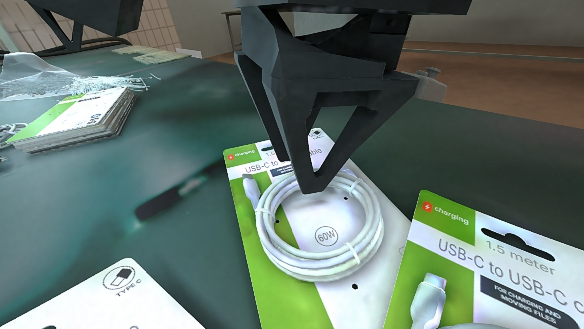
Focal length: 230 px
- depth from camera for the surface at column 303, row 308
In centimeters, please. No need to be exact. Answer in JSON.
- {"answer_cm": 11}
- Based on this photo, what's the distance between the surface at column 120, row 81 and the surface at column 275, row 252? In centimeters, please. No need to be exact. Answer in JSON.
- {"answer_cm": 60}
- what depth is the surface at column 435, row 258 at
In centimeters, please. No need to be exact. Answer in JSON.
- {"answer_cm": 12}
